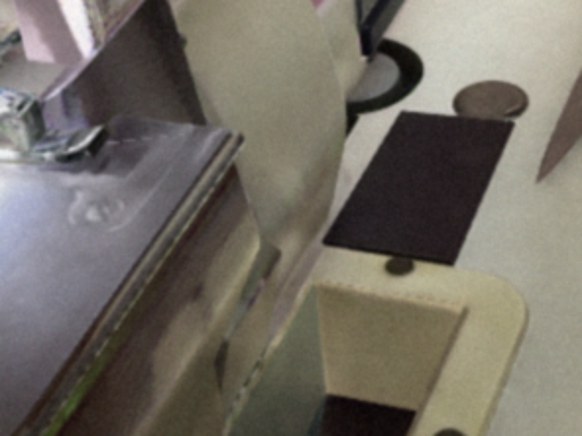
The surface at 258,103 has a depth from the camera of 40cm.
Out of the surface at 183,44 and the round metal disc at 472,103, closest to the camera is the surface at 183,44.
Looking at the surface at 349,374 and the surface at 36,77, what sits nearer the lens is the surface at 36,77.
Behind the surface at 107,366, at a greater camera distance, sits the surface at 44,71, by 7cm.
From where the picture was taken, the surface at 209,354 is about 36cm away.
